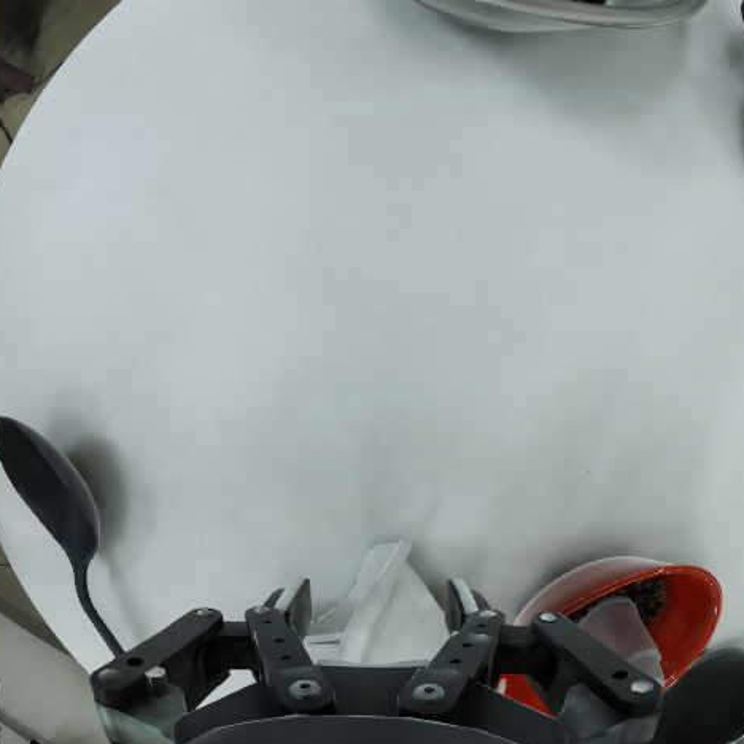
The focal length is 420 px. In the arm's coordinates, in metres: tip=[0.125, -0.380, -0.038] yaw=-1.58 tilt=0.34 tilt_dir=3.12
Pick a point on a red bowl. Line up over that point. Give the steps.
Red bowl: at (700, 608)
Spot straight below the gripper: (378, 586)
Error right in the picture ≈ 0.210 m
Error up in the picture ≈ -0.058 m
Picture right, in the arm's axes = (cos(yaw), sin(yaw)) = (cos(-1.58), sin(-1.58)) = (-0.009, -1.000)
Picture up, in the arm's axes = (-sin(yaw), cos(yaw)) = (1.000, -0.009)
Move = error right × picture right + error up × picture up = 0.210 × (-0.009, -1.000) + (-0.058) × (1.000, -0.009) = (-0.060, -0.209) m
Goal = tip + move = (0.125, -0.380) + (-0.060, -0.209) = (0.065, -0.589) m
Distance to move = √((-0.060)² + (-0.209)²) = 0.217 m
Lined up already (within 0.02 m)? 0.217 ≥ 0.02, so no
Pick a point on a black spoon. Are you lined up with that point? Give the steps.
Black spoon: at (59, 498)
Spot straight below the gripper: (378, 586)
Error right in the picture ≈ -0.218 m
Error up in the picture ≈ 0.003 m
Picture right, in the arm's axes = (cos(yaw), sin(yaw)) = (cos(-1.58), sin(-1.58)) = (-0.009, -1.000)
Picture up, in the arm's axes = (-sin(yaw), cos(yaw)) = (1.000, -0.009)
Move = error right × picture right + error up × picture up = -0.218 × (-0.009, -1.000) + 0.003 × (1.000, -0.009) = (0.005, 0.218) m
Goal = tip + move = (0.125, -0.380) + (0.005, 0.218) = (0.130, -0.162) m
Distance to move = √(0.005² + 0.218²) = 0.218 m
Lined up (within 0.02 m)? 0.218 ≥ 0.02, so no
